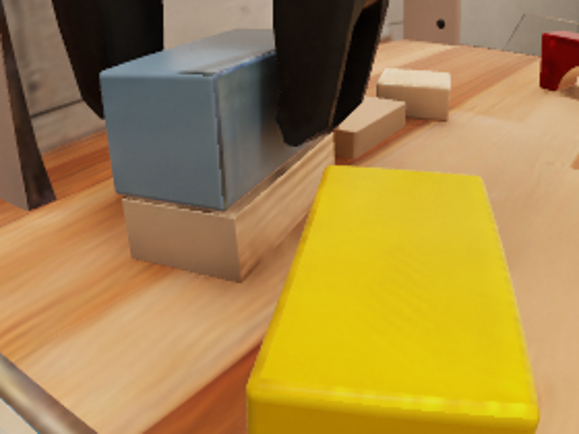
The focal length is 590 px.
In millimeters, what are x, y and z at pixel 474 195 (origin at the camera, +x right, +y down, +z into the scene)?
(30, -4, 92)

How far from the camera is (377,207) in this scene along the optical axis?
3.45 inches

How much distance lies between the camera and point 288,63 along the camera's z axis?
0.373 ft

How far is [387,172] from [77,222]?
0.09m

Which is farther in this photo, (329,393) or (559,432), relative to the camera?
(559,432)

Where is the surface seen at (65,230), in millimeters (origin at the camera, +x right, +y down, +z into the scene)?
(-60, 3, 149)

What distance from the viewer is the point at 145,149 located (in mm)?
118

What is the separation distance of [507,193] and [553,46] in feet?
0.50

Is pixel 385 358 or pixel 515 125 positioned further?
pixel 515 125

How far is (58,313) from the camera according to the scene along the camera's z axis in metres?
0.11

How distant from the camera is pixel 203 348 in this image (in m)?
0.10

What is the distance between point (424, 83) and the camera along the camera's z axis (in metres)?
0.22

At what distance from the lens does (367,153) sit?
0.20 m

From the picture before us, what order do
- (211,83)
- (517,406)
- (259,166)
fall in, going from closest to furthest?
(517,406) → (211,83) → (259,166)

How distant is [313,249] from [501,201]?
0.10 meters

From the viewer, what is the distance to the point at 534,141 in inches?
8.22

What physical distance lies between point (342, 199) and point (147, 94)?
0.154 ft

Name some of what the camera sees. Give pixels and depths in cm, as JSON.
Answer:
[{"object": "plain wooden block", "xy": [201, 240], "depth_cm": 12.2}, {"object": "blue block", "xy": [176, 120], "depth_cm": 11.2}, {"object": "red arch", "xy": [559, 60], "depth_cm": 27.3}]
